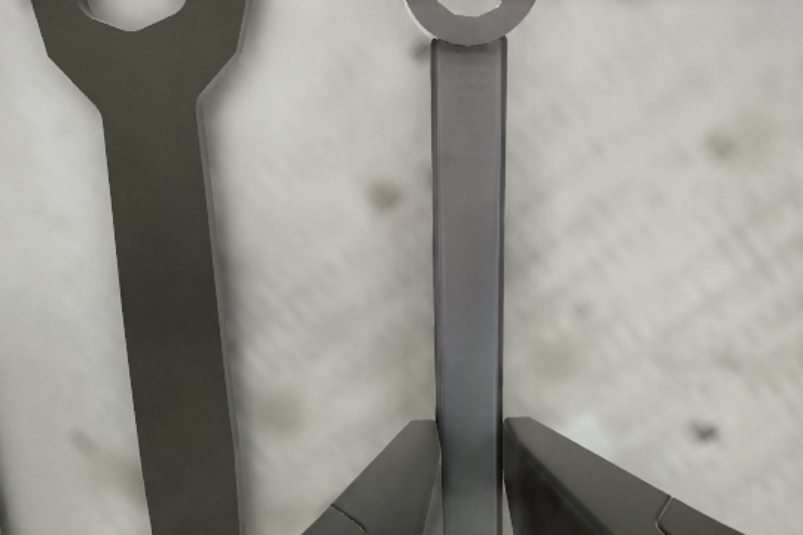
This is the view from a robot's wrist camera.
Question: Align with the wide open ended wrench @ 176,208: left or right?
Options: right | left
Answer: left

Question: Report the wide open ended wrench @ 176,208's offset above or below the gripper's aim line in the gripper's frame.
Options: up 3.5 centimeters | down 3.5 centimeters
Answer: up 3.5 centimeters

